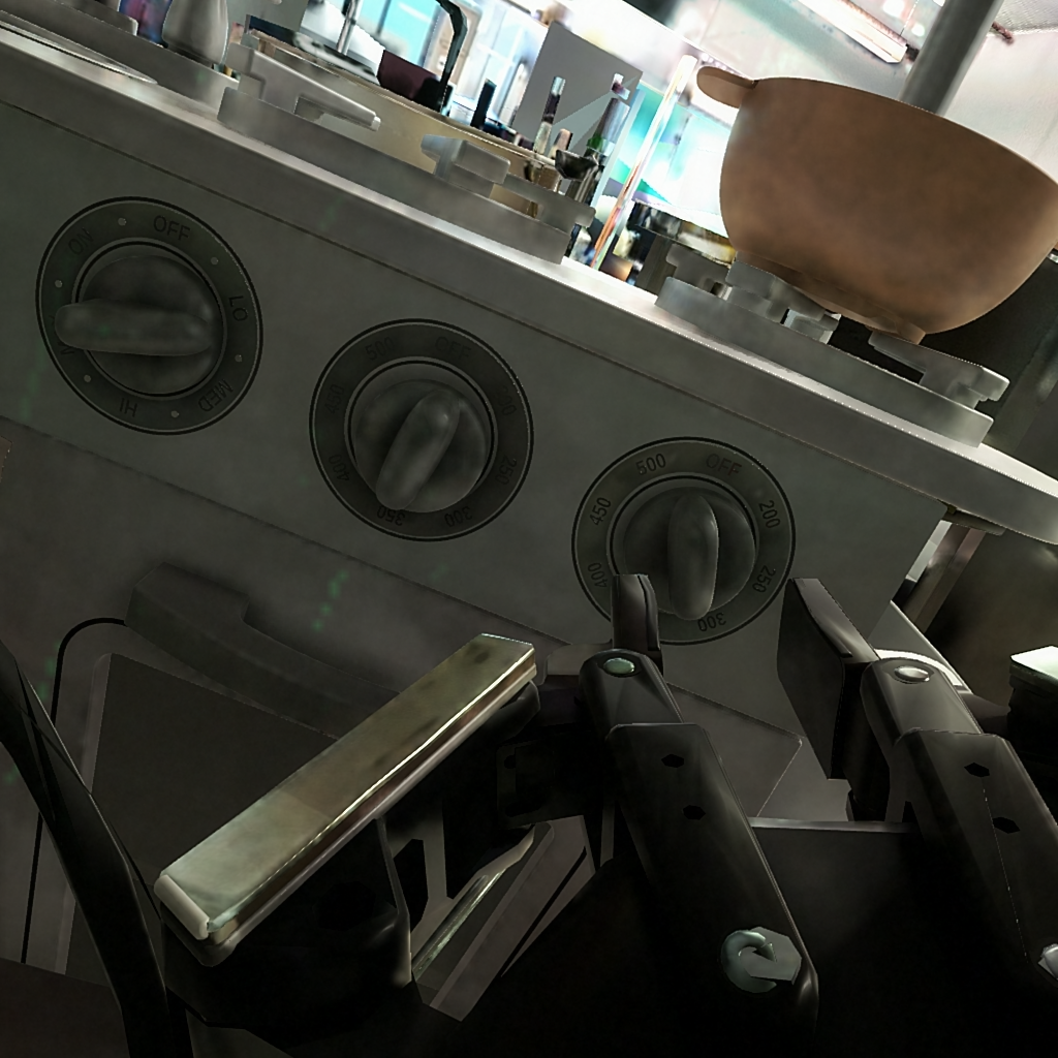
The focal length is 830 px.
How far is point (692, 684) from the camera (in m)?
0.23
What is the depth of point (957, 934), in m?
0.08
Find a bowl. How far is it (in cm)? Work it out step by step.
Pixel: (801, 155)
Opposite edges: (724, 152), (1033, 272)
Apparent size = √((1033 - 724)² + (272 - 152)²) = 331 px
Real size ≈ 10.8 cm
Depth = focal length · real size / apparent size = 830 · 10.8 / 331 = 27.1 cm
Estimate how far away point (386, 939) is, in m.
0.07
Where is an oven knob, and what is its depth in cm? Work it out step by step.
Pixel: (704, 563)
Opposite edges: (646, 501), (733, 597)
Apparent size = √((733 - 646)² + (597 - 501)²) = 130 px
Real size ≈ 3.4 cm
Depth = focal length · real size / apparent size = 830 · 3.4 / 130 = 21.7 cm
